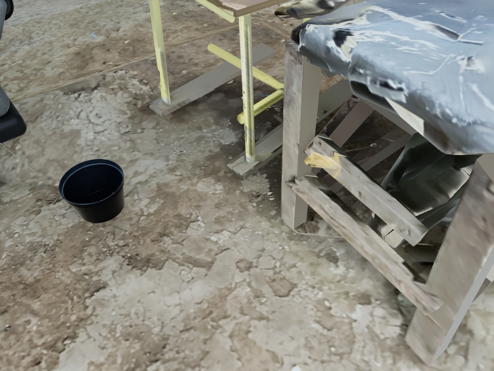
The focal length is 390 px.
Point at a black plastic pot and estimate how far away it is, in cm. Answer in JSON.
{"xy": [102, 180], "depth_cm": 99.4}
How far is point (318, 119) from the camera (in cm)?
119.9
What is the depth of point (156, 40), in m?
1.08
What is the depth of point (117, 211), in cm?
94.6
